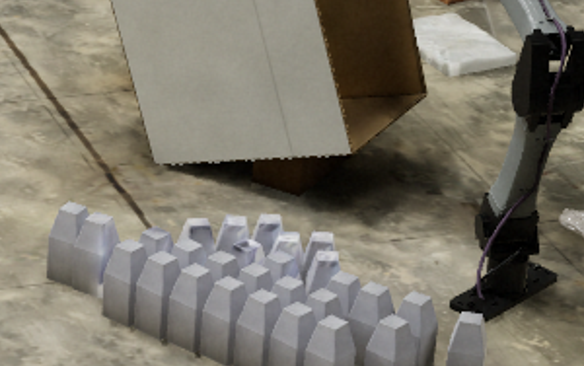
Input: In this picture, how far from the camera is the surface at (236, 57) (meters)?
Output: The depth is 4.5 meters.
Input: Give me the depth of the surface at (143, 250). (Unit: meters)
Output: It's 4.2 meters away.
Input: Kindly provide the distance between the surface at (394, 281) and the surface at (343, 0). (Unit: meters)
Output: About 0.6 meters.
